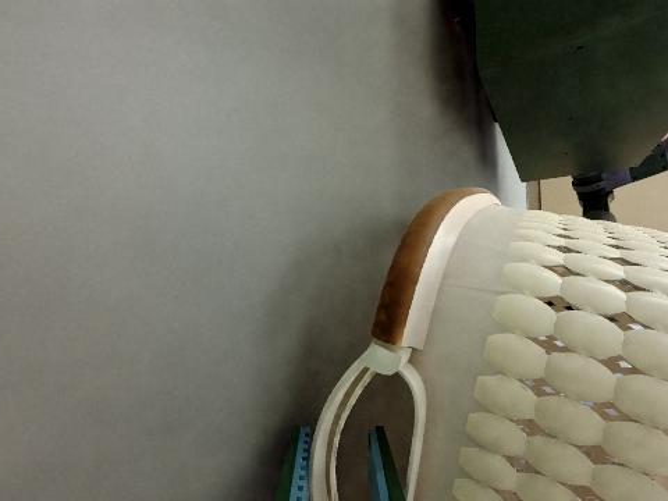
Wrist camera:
### How far into the scene is point (543, 27), counting from the camera (centimetres)? Just the number.
24.9

### Camera distance of point (482, 365) (centimetres)? Just the number.
10.0

### Say how far point (377, 157) is from point (482, 365). (Unit: centimetres) Just the number.
15.8

### Say the depth of point (273, 98). (Unit: centimetres) Just the number.
13.6

### Point (611, 124) is how far from point (543, 27) (centimetres)? Just the number.
24.2

### Please report the distance between the lens and point (377, 157). (Unit: centimetres) Just the number.
21.7

